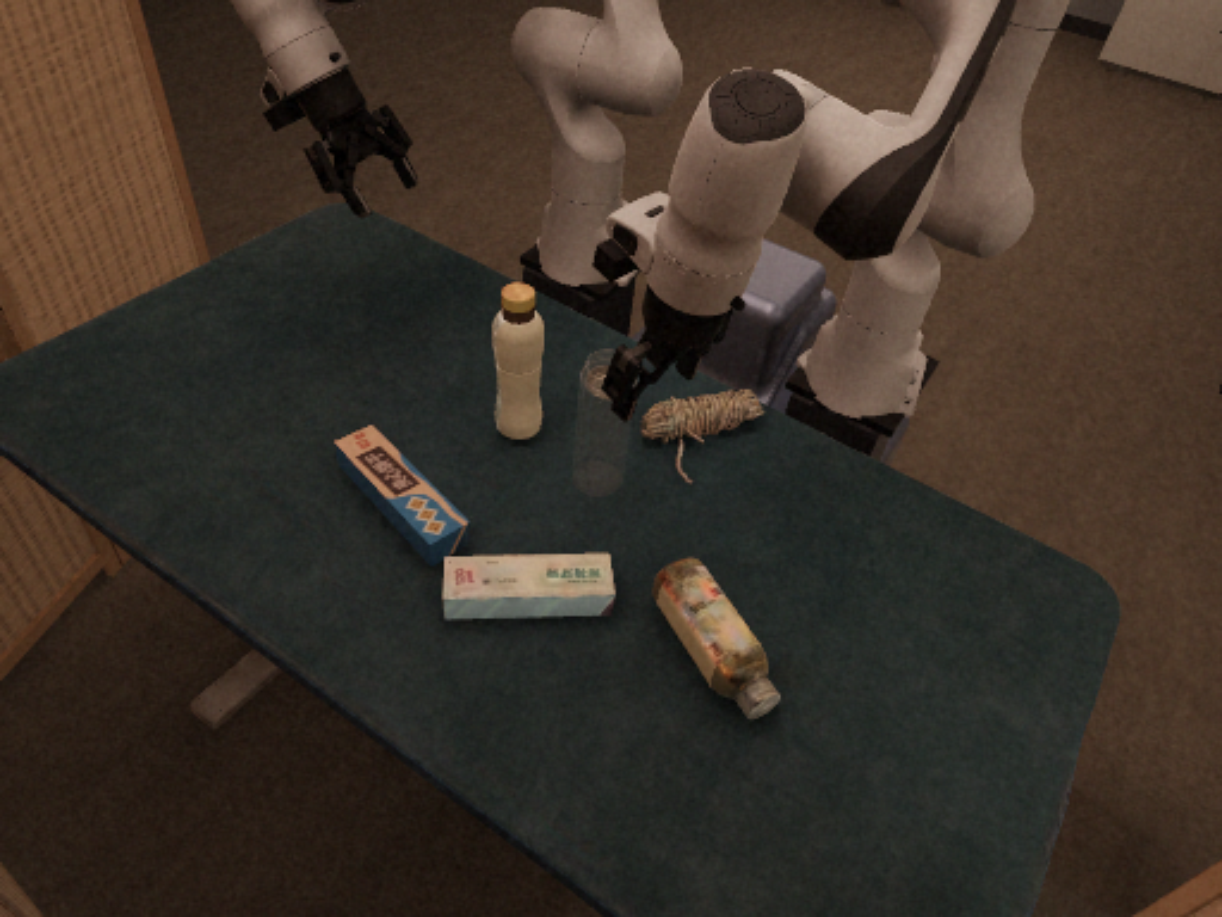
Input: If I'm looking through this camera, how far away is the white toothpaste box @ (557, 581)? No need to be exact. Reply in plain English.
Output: Approximately 97 cm.
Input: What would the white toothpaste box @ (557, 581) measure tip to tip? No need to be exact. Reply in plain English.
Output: Probably 19 cm.
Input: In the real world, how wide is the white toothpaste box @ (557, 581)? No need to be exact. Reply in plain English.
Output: Something like 7 cm.
